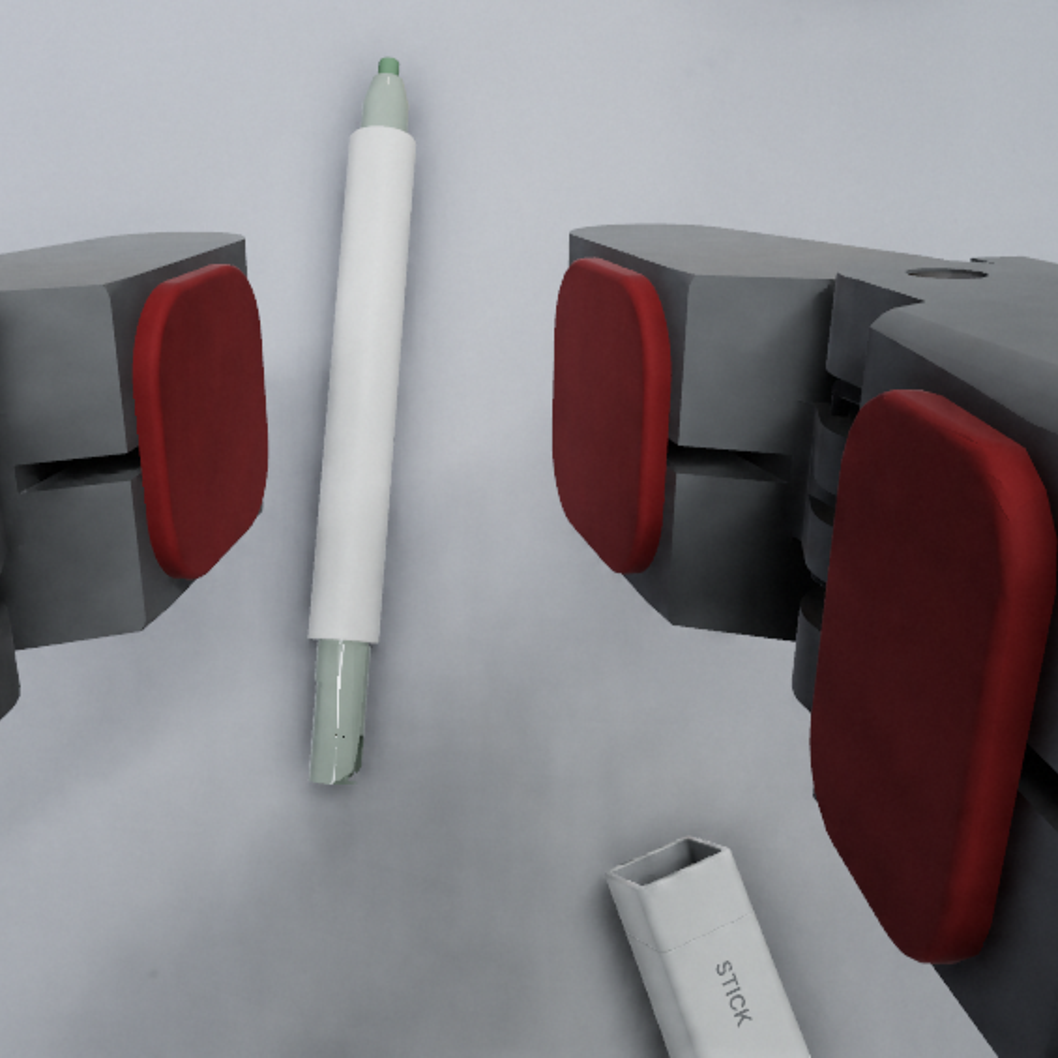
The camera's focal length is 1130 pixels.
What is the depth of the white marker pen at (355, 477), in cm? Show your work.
True size: about 13.2 cm
Opposite edges: (332, 784), (388, 56)
Apparent size = sqrt((388 - 332)^2 + (784 - 56)^2) = 730 px
Depth = focal length * true size / apparent size = 1130 * 13.2 / 730 = 20.4 cm
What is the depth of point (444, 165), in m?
0.219
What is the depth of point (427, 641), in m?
0.207
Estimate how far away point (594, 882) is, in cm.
20.8
